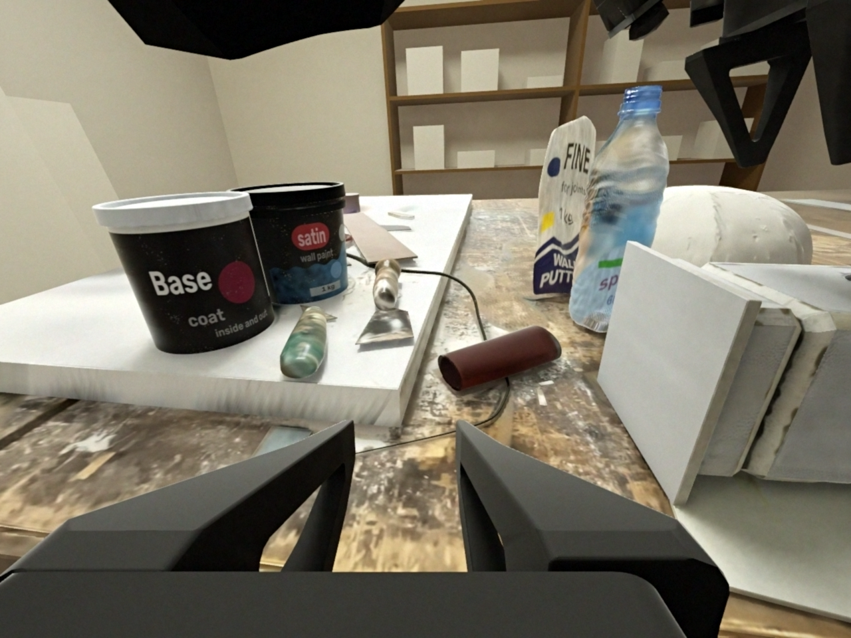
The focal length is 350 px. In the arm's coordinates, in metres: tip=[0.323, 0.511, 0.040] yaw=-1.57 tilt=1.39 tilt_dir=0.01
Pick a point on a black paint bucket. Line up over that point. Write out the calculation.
Black paint bucket: at (223, 275)
Going straight down, the gripper lands at: (419, 611)
Offset right in the picture ≈ -0.161 m
Offset up in the picture ≈ 0.193 m
Picture right, in the arm's axes = (cos(yaw), sin(yaw)) = (cos(-1.57), sin(-1.57)) = (0.001, -1.000)
Picture up, in the arm's axes = (-sin(yaw), cos(yaw)) = (1.000, 0.001)
Move = offset right · picture right + offset up · picture up = -0.161 · (0.001, -1.000) + 0.193 · (1.000, 0.001) = (0.193, 0.161) m
New position = tip + move = (0.323, 0.511) + (0.193, 0.161) = (0.516, 0.672) m
Distance to move = √(0.193² + 0.161²) = 0.251 m
Already lined up (within 0.02 m)? 0.251 ≥ 0.02, so no
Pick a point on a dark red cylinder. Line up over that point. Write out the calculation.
Dark red cylinder: at (512, 360)
Going straight down, the gripper lands at: (419, 611)
Offset right in the picture ≈ 0.079 m
Offset up in the picture ≈ 0.169 m
Picture right, in the arm's axes = (cos(yaw), sin(yaw)) = (cos(-1.57), sin(-1.57)) = (0.001, -1.000)
Picture up, in the arm's axes = (-sin(yaw), cos(yaw)) = (1.000, 0.001)
Move = offset right · picture right + offset up · picture up = 0.079 · (0.001, -1.000) + 0.169 · (1.000, 0.001) = (0.169, -0.079) m
New position = tip + move = (0.323, 0.511) + (0.169, -0.079) = (0.492, 0.432) m
Distance to move = √(0.169² + (-0.079)²) = 0.187 m
Already lined up (within 0.02 m)? 0.187 ≥ 0.02, so no
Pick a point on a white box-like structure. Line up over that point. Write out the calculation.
White box-like structure: at (758, 347)
Going straight down, the gripper lands at: (419, 611)
Offset right in the picture ≈ 0.164 m
Offset up in the picture ≈ 0.056 m
Picture right, in the arm's axes = (cos(yaw), sin(yaw)) = (cos(-1.57), sin(-1.57)) = (0.001, -1.000)
Picture up, in the arm's axes = (-sin(yaw), cos(yaw)) = (1.000, 0.001)
Move = offset right · picture right + offset up · picture up = 0.164 · (0.001, -1.000) + 0.056 · (1.000, 0.001) = (0.056, -0.164) m
New position = tip + move = (0.323, 0.511) + (0.056, -0.164) = (0.379, 0.347) m
Distance to move = √(0.056² + (-0.164)²) = 0.173 m
Already lined up (within 0.02 m)? 0.173 ≥ 0.02, so no
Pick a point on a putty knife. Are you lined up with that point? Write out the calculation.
Putty knife: at (312, 327)
Going straight down, the gripper lands at: (419, 611)
Offset right in the picture ≈ -0.089 m
Offset up in the picture ≈ 0.176 m
Picture right, in the arm's axes = (cos(yaw), sin(yaw)) = (cos(-1.57), sin(-1.57)) = (0.001, -1.000)
Picture up, in the arm's axes = (-sin(yaw), cos(yaw)) = (1.000, 0.001)
Move = offset right · picture right + offset up · picture up = -0.089 · (0.001, -1.000) + 0.176 · (1.000, 0.001) = (0.176, 0.089) m
New position = tip + move = (0.323, 0.511) + (0.176, 0.089) = (0.499, 0.600) m
Distance to move = √(0.176² + 0.089²) = 0.197 m
Lined up (within 0.02 m)? 0.197 ≥ 0.02, so no
